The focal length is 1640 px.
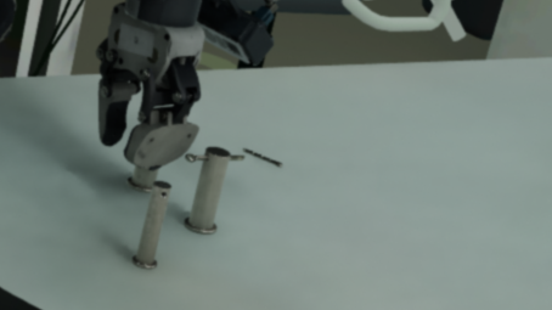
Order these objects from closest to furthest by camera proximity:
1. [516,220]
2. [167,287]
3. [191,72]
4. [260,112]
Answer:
[167,287]
[191,72]
[516,220]
[260,112]

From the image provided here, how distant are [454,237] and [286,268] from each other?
20.3 centimetres

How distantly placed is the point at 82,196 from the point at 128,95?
0.091m

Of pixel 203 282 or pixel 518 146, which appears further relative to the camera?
pixel 518 146

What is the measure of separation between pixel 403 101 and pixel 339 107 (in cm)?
10.0

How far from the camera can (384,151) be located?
61.09 inches

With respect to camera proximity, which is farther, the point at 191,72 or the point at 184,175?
the point at 184,175

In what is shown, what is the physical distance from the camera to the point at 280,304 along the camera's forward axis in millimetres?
1178

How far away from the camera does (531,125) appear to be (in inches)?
68.75

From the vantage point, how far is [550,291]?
4.349ft

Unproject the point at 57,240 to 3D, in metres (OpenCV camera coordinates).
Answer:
(-0.159, 0.062, 1.189)

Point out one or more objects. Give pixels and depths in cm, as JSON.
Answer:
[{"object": "silver metal pin", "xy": [208, 204], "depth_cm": 125.7}]

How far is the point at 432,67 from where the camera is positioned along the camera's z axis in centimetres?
186.7

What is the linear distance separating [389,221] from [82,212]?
28.0 centimetres

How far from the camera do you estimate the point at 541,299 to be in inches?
51.36

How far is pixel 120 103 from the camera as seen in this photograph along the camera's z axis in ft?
4.277

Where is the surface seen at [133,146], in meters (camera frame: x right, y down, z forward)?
(-0.110, -0.007, 1.253)

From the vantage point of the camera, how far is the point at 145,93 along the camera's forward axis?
4.079 feet
